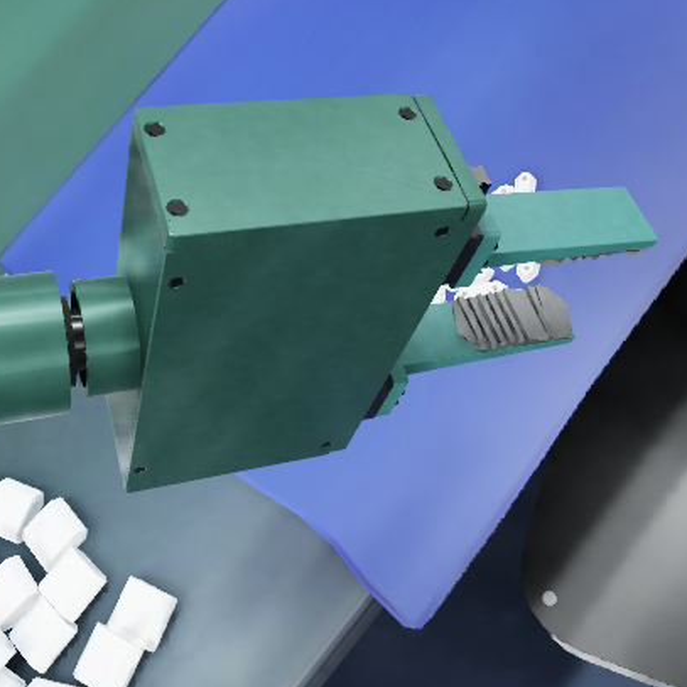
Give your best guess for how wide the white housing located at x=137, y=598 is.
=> About 3.3 centimeters.
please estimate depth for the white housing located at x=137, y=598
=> About 53.4 centimeters.
